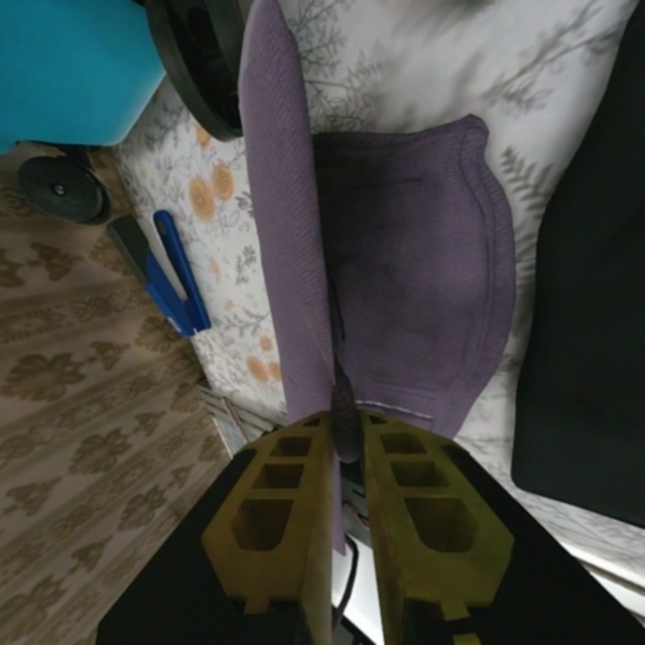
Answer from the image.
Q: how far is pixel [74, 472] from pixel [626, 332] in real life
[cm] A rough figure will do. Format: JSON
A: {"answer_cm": 58}
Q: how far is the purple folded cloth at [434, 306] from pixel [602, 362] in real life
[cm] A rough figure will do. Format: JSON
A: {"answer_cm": 7}
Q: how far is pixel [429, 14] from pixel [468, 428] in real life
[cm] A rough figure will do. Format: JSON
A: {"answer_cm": 23}
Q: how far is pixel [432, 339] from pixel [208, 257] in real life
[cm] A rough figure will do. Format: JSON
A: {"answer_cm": 25}
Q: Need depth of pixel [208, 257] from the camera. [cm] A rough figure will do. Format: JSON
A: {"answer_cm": 25}
